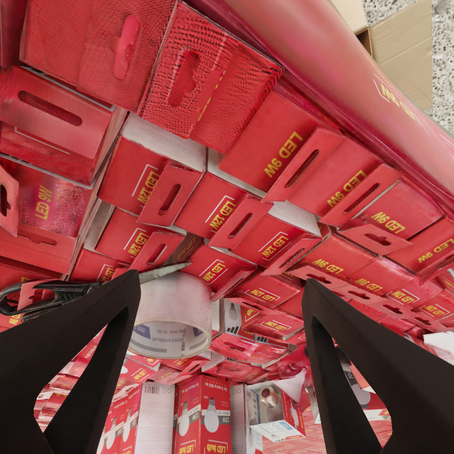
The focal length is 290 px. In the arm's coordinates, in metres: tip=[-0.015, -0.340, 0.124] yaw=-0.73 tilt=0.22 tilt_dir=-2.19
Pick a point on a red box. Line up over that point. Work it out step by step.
Red box: pixel (321, 197)
Spot straight below the gripper: (225, 167)
Error right in the picture ≈ 0.071 m
Error up in the picture ≈ -0.022 m
Picture right, in the arm's axes = (cos(yaw), sin(yaw)) = (cos(-0.73), sin(-0.73)) = (0.745, -0.667)
Picture up, in the arm's axes = (-sin(yaw), cos(yaw)) = (0.667, 0.745)
Move = error right × picture right + error up × picture up = 0.071 × (0.745, -0.667) + (-0.022) × (0.667, 0.745) = (0.038, -0.064) m
New position = tip + move = (-0.015, -0.340) + (0.038, -0.064) = (0.023, -0.404) m
Distance to move = √(0.038² + (-0.064)²) = 0.074 m
Lined up already (within 0.02 m)? 0.074 ≥ 0.02, so no
